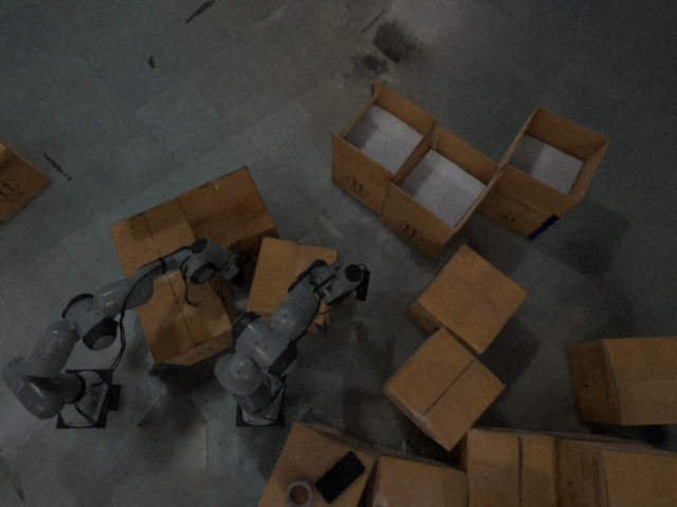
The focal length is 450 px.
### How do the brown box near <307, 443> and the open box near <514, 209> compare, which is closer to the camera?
The brown box.

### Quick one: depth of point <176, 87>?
2.56 meters.

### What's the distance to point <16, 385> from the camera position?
1.52 meters.

